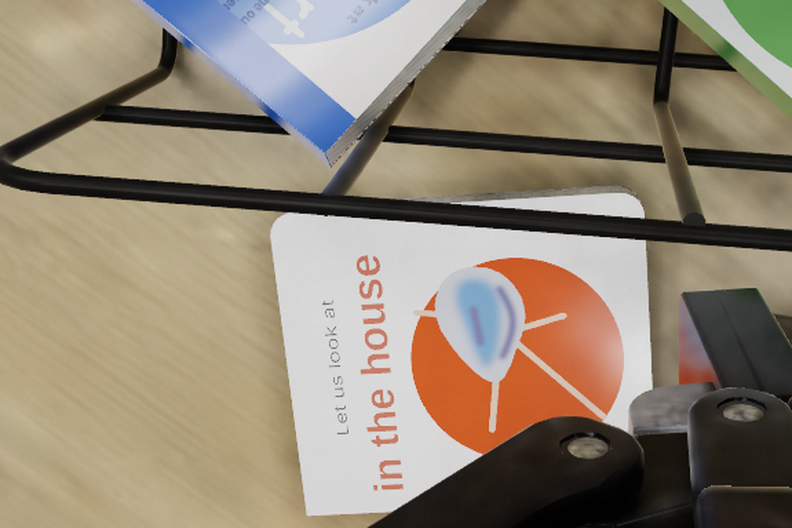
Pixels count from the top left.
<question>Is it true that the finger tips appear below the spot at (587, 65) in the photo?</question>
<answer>Yes.</answer>
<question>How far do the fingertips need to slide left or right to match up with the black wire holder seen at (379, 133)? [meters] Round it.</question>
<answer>I'd say 0.06 m left.</answer>
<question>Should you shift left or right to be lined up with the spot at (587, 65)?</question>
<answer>Left, I think.</answer>
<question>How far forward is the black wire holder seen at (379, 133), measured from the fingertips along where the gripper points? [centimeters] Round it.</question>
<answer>Around 9 cm to go.</answer>
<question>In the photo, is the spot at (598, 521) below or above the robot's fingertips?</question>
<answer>The spot at (598, 521) appears below the robot's fingertips in the photo.</answer>
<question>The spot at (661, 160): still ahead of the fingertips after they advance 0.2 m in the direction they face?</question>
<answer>No</answer>
